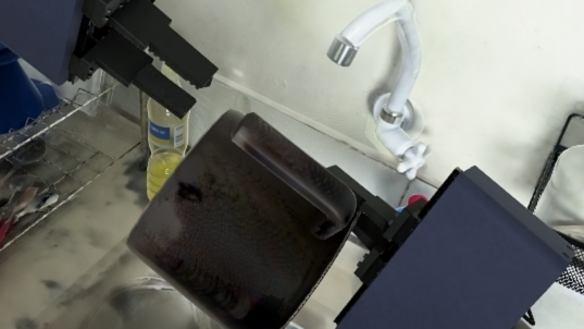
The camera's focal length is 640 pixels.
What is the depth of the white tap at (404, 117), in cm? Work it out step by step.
Physical size ≈ 6.7 cm
Edges: (380, 142), (418, 104)
Size in the image = √((418 − 380)² + (142 − 104)²) = 54 px
Distance = focal length × physical size / size in the image = 640 × 6.7 / 54 = 79.4 cm
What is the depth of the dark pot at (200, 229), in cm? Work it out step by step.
Physical size ≈ 12.1 cm
Edges: (175, 168), (317, 286)
Size in the image = √((317 − 175)² + (286 − 168)²) = 185 px
Distance = focal length × physical size / size in the image = 640 × 12.1 / 185 = 41.9 cm
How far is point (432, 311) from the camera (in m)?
0.415
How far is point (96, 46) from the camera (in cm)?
39.7
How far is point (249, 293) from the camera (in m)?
0.422
